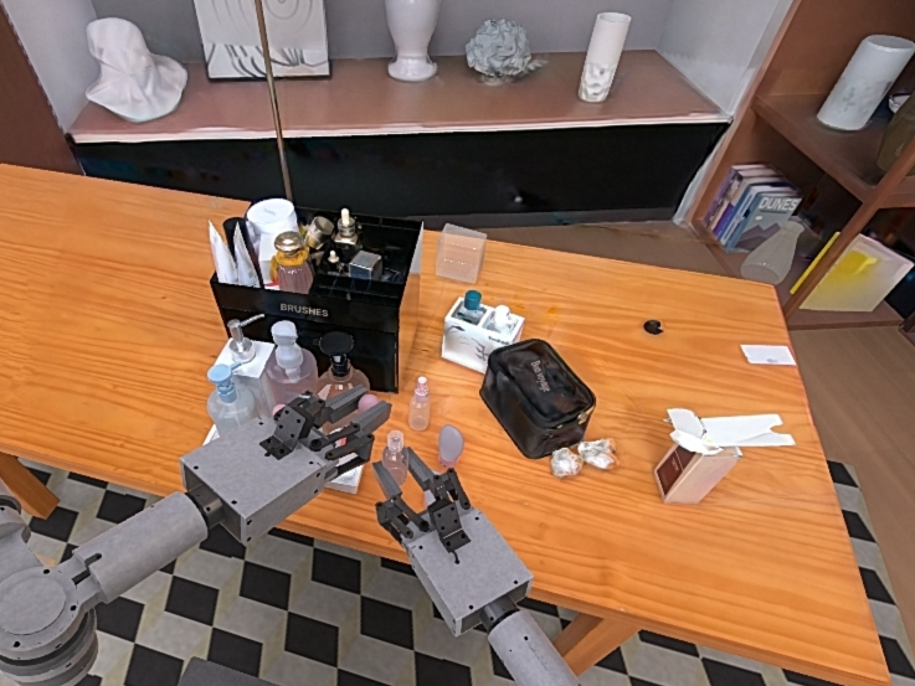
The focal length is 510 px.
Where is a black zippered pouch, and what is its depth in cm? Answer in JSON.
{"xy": [523, 392], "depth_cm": 78.2}
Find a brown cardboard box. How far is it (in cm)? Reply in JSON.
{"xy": [716, 443], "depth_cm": 64.7}
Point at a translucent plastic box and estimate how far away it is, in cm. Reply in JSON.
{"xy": [453, 258], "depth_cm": 105.8}
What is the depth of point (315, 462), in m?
0.469
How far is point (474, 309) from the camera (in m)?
0.868
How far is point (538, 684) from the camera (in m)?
0.430
